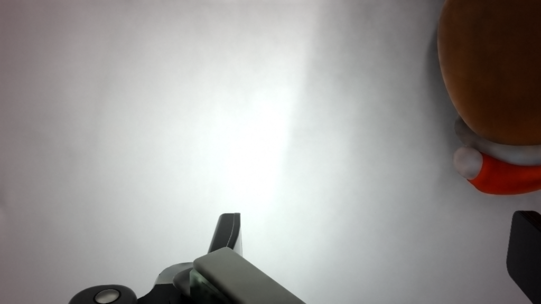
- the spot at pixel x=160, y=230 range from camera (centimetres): 33
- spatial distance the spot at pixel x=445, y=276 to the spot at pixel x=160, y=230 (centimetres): 19
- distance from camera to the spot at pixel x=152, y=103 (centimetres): 30
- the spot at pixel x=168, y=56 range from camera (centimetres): 30
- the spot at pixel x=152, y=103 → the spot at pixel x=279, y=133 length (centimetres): 8
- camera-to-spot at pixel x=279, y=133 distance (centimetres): 31
